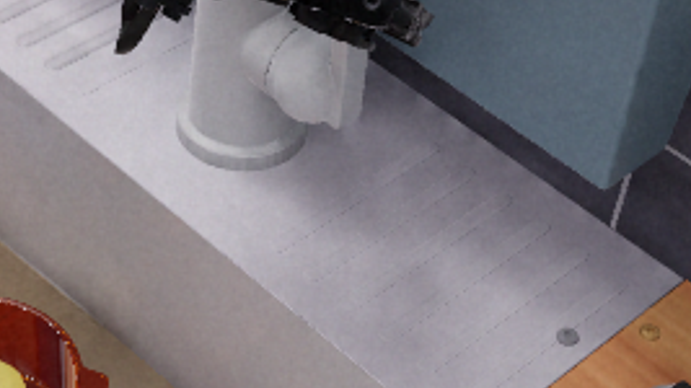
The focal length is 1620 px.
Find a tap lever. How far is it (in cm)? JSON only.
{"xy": [329, 68], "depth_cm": 54.3}
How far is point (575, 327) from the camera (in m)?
0.554
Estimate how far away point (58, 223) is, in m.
0.656
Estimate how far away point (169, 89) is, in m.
0.623
